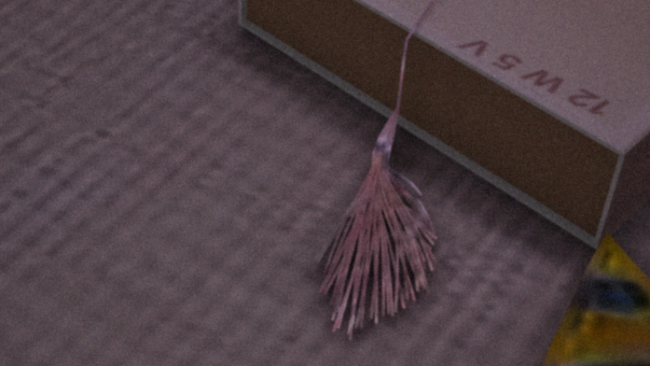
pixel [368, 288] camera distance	0.366 m
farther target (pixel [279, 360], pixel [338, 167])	Pixel [338, 167]
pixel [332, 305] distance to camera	0.361 m
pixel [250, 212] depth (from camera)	0.386 m
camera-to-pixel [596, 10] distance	0.398 m
